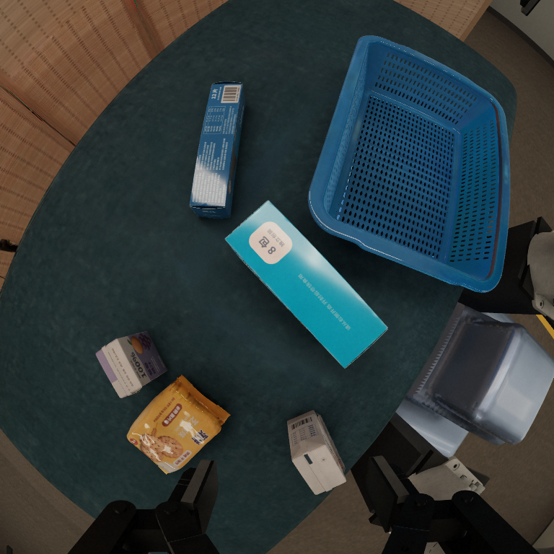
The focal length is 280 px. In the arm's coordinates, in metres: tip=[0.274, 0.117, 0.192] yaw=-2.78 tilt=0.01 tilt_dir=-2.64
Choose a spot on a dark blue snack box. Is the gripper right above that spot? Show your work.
Dark blue snack box: pixel (221, 160)
Where the gripper would land: (280, 363)
Offset right in the picture ≈ -0.078 m
Offset up in the picture ≈ 0.267 m
Picture right, in the arm's axes = (cos(yaw), sin(yaw)) = (cos(-2.78), sin(-2.78)) = (-0.935, -0.354)
Picture up, in the arm's axes = (-sin(yaw), cos(yaw)) = (0.354, -0.935)
Move = offset right · picture right + offset up · picture up = -0.078 · (-0.935, -0.354) + 0.267 · (0.354, -0.935) = (0.167, -0.222) m
Target = tip + move = (0.274, 0.117) + (0.167, -0.222) = (0.441, -0.105) m
Distance to move = √(0.167² + (-0.222)²) = 0.278 m
Lined up (within 0.02 m)? 0.278 ≥ 0.02, so no
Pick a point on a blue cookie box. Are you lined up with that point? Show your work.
Blue cookie box: pixel (322, 287)
Where the gripper would land: (280, 363)
Offset right in the picture ≈ 0.033 m
Offset up in the picture ≈ 0.099 m
Picture right, in the arm's axes = (cos(yaw), sin(yaw)) = (cos(-2.78), sin(-2.78)) = (-0.935, -0.354)
Picture up, in the arm's axes = (-sin(yaw), cos(yaw)) = (0.354, -0.935)
Move = offset right · picture right + offset up · picture up = 0.033 · (-0.935, -0.354) + 0.099 · (0.354, -0.935) = (0.004, -0.104) m
Target = tip + move = (0.274, 0.117) + (0.004, -0.104) = (0.278, 0.013) m
Distance to move = √(0.004² + (-0.104)²) = 0.104 m
Lined up (within 0.02 m)? 0.104 ≥ 0.02, so no
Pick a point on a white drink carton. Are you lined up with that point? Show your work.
White drink carton: pixel (306, 434)
Where the gripper would land: (280, 363)
Offset right in the picture ≈ 0.030 m
Offset up in the picture ≈ -0.074 m
Picture right, in the arm's axes = (cos(yaw), sin(yaw)) = (cos(-2.78), sin(-2.78)) = (-0.935, -0.354)
Picture up, in the arm's axes = (-sin(yaw), cos(yaw)) = (0.354, -0.935)
Move = offset right · picture right + offset up · picture up = 0.030 · (-0.935, -0.354) + (-0.074) · (0.354, -0.935) = (-0.054, 0.059) m
Target = tip + move = (0.274, 0.117) + (-0.054, 0.059) = (0.220, 0.176) m
Distance to move = √((-0.054)² + 0.059²) = 0.080 m
Lined up (within 0.02 m)? 0.080 ≥ 0.02, so no
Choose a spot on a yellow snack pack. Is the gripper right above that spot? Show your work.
Yellow snack pack: pixel (190, 423)
Where the gripper would land: (280, 363)
Offset right in the picture ≈ -0.117 m
Offset up in the picture ≈ -0.074 m
Picture right, in the arm's axes = (cos(yaw), sin(yaw)) = (cos(-2.78), sin(-2.78)) = (-0.935, -0.354)
Picture up, in the arm's axes = (-sin(yaw), cos(yaw)) = (0.354, -0.935)
Move = offset right · picture right + offset up · picture up = -0.117 · (-0.935, -0.354) + (-0.074) · (0.354, -0.935) = (0.083, 0.111) m
Target = tip + move = (0.274, 0.117) + (0.083, 0.111) = (0.357, 0.228) m
Distance to move = √(0.083² + 0.111²) = 0.139 m
Lined up (within 0.02 m)? 0.139 ≥ 0.02, so no
